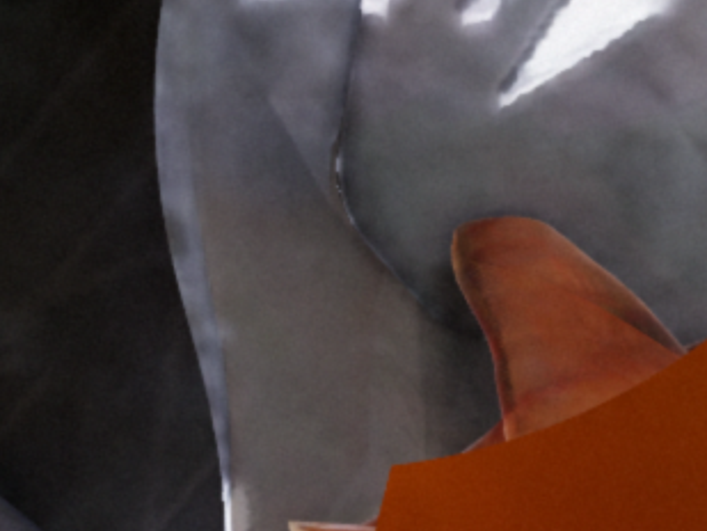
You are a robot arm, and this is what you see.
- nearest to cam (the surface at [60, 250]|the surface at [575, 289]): surface at [575, 289]
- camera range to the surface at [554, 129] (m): 0.911
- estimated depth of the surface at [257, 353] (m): 0.832
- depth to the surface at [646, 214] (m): 0.941
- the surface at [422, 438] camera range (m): 0.839
